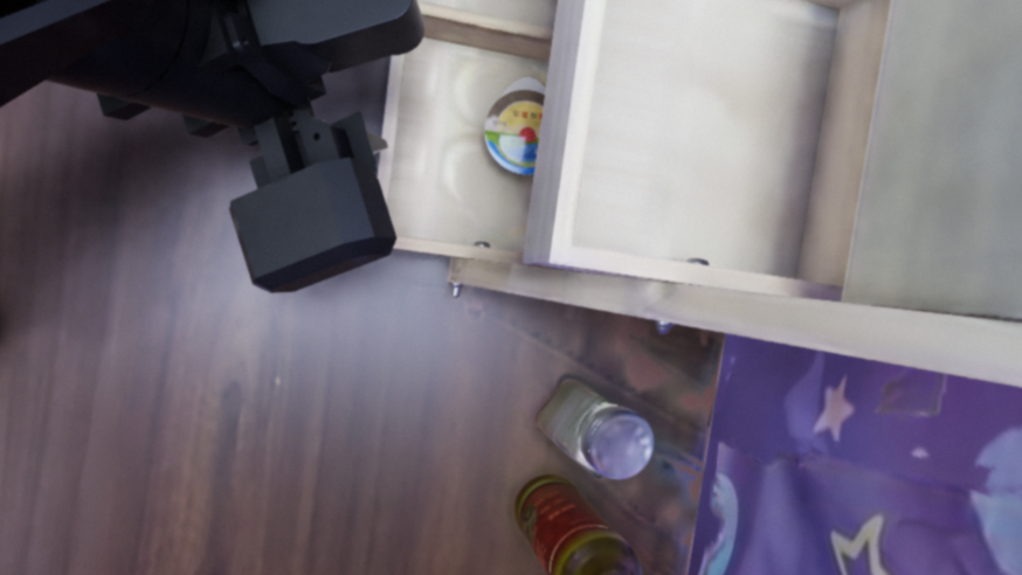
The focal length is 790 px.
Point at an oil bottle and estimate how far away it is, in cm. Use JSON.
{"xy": [556, 527], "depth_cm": 44.6}
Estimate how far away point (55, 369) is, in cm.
45.9
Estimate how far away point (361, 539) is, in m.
0.51
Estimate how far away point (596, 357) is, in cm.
53.6
